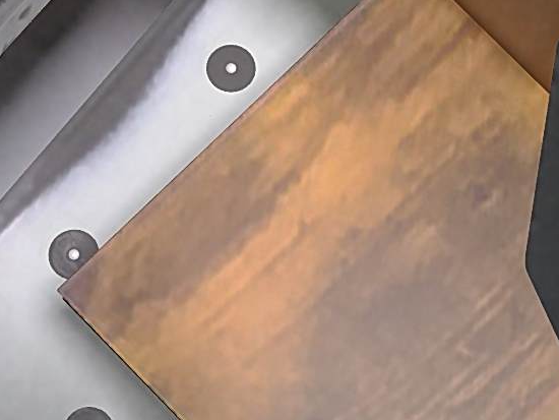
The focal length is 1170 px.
Query: How much distance separates the camera from the spot at (x=11, y=346)?
Options: 45.5 cm | 15.1 cm | 26.2 cm | 79.1 cm
Result: 45.5 cm
Query: How much distance separates the camera from the spot at (x=9, y=55)?
Options: 70.7 cm | 146.4 cm | 210.6 cm | 101.8 cm
Result: 70.7 cm
Query: How much distance separates the camera from the spot at (x=171, y=302)?
Options: 18.0 cm | 33.7 cm
Result: 33.7 cm
Query: How much distance separates the camera from the spot at (x=345, y=41)?
Options: 35.6 cm | 152.3 cm | 73.6 cm
Result: 35.6 cm
